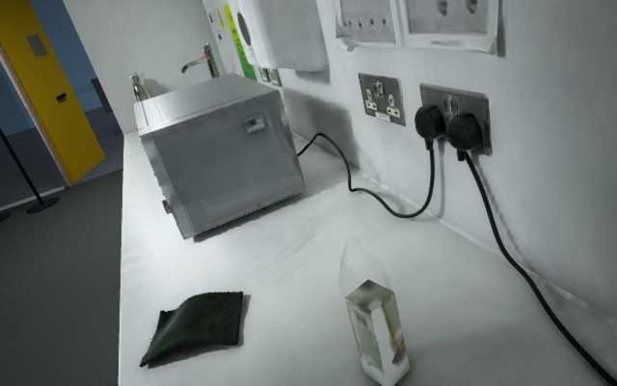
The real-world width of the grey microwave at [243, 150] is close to 29 centimeters.
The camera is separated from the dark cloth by 66 centimeters.
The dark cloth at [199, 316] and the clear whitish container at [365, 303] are 32 centimeters apart.
